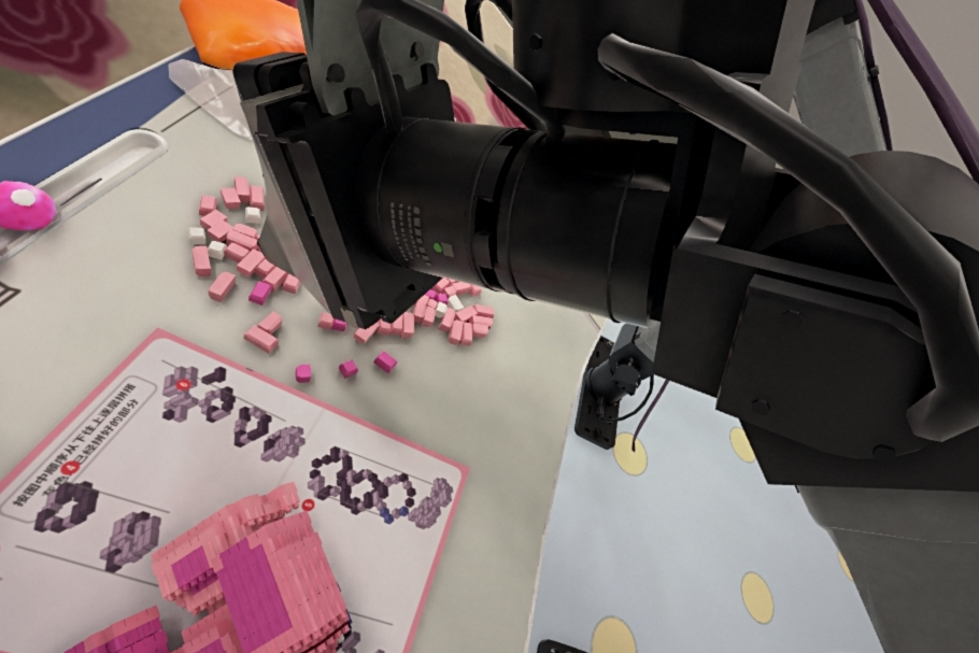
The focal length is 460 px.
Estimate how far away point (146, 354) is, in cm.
24.3
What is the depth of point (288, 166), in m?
0.159
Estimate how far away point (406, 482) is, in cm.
27.6
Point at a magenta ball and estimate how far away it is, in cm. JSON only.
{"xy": [29, 208], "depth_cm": 23.9}
